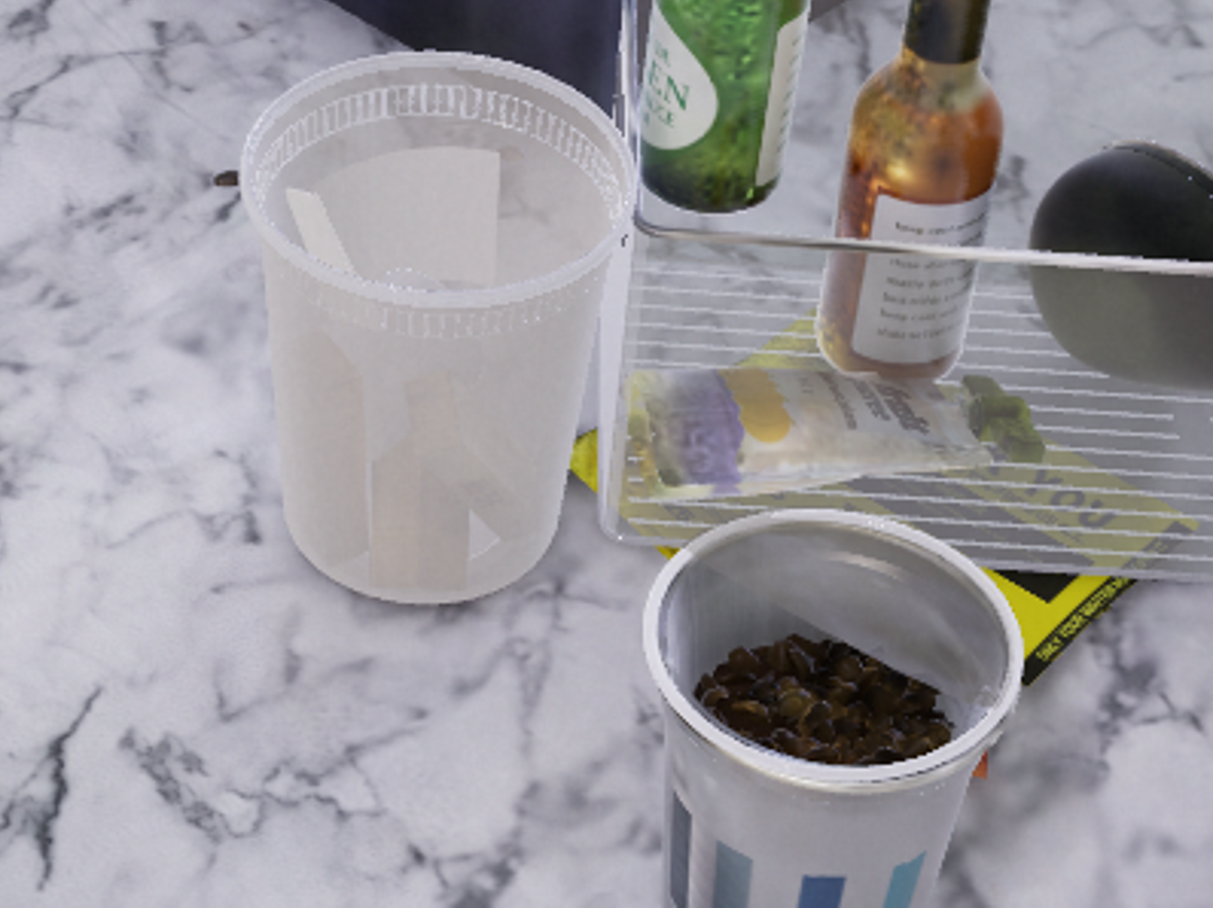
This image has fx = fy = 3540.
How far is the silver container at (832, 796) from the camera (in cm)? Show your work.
Real size ≈ 7.9 cm
Edge pixels: (664, 799), (963, 795)
Size in pixels = √((963 − 664)² + (799 − 795)²) = 299 px
Distance from the camera = focal length × real size / size in pixels = 3540 × 7.9 / 299 = 93.5 cm
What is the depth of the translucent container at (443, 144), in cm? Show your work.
Real size ≈ 16.6 cm
Edge pixels: (420, 52), (493, 590)
Size in pixels = √((493 − 420)² + (590 − 52)²) = 543 px
Distance from the camera = focal length × real size / size in pixels = 3540 × 16.6 / 543 = 108.2 cm
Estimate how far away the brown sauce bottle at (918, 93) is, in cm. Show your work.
Real size ≈ 4.4 cm
Edge pixels: (862, 84), (1002, 108)
Size in pixels = √((1002 − 862)² + (108 − 84)²) = 142 px
Distance from the camera = focal length × real size / size in pixels = 3540 × 4.4 / 142 = 109.7 cm
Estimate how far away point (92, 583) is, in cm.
109.1
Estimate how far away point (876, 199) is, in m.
1.121
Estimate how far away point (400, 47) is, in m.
1.314
